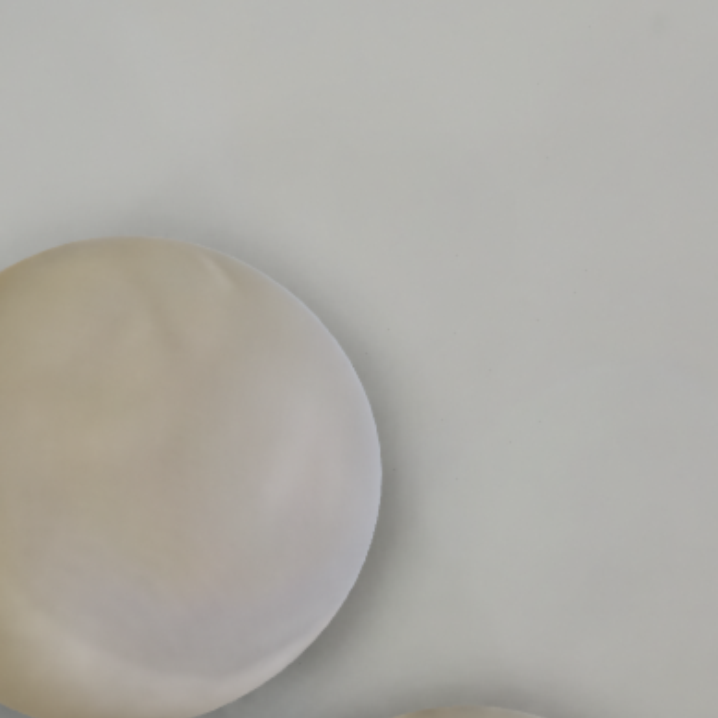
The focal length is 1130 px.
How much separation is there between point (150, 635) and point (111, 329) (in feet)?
0.095

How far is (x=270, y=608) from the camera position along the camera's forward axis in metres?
0.110

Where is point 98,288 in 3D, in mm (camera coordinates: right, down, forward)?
(-25, -7, 111)

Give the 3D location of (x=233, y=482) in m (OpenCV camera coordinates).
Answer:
(-0.012, 0.012, 0.107)

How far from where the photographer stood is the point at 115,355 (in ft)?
0.351

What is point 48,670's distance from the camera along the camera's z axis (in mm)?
105

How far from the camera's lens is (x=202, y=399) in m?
0.107

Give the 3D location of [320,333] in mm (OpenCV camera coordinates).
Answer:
(-4, -3, 122)

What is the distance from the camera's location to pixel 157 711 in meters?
0.111

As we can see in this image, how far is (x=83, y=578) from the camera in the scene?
0.102 metres

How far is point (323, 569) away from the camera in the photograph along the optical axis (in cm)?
11.4

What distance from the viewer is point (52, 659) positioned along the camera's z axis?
105 mm

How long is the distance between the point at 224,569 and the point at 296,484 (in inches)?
0.43

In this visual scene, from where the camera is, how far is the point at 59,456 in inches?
4.05

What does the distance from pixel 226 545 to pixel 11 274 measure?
36 mm
